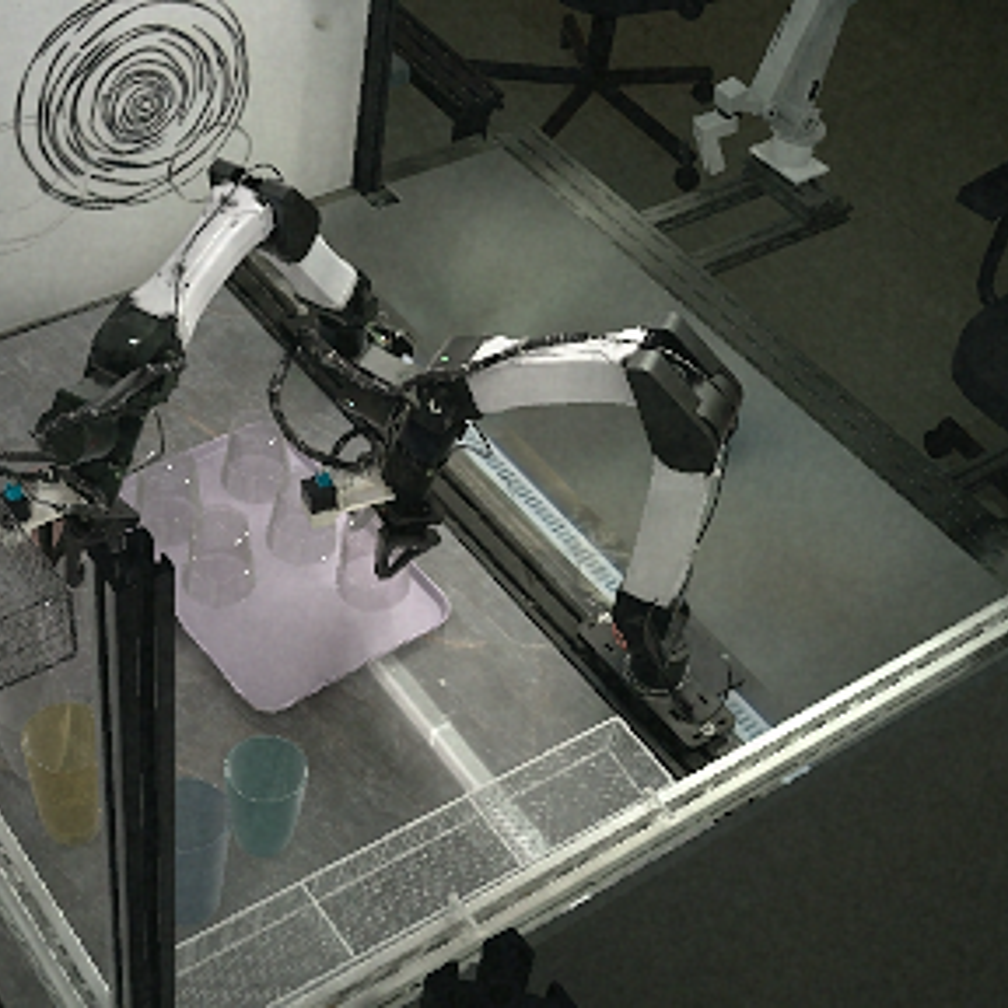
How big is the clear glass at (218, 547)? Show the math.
Actual span ≈ 11.6 cm
Edges: (218, 504), (218, 608)
Span in pixels = 608 - 504 = 104 px
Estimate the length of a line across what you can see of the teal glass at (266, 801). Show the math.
Actual span ≈ 12.1 cm
Edges: (266, 735), (266, 857)
Span in pixels = 857 - 735 = 122 px
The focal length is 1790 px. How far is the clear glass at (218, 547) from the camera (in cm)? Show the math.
Distance = focal length * actual span / span in pixels = 1790 * 11.6 / 104 = 199.7 cm
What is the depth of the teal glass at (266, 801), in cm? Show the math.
Distance = focal length * actual span / span in pixels = 1790 * 12.1 / 122 = 177.5 cm
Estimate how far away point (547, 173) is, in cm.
262.3
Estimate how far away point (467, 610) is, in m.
2.016
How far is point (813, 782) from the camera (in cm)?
73.3
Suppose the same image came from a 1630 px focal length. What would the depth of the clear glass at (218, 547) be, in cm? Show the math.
Distance = focal length * actual span / span in pixels = 1630 * 11.6 / 104 = 181.8 cm
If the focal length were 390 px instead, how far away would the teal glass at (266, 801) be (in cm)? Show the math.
Distance = focal length * actual span / span in pixels = 390 * 12.1 / 122 = 38.7 cm
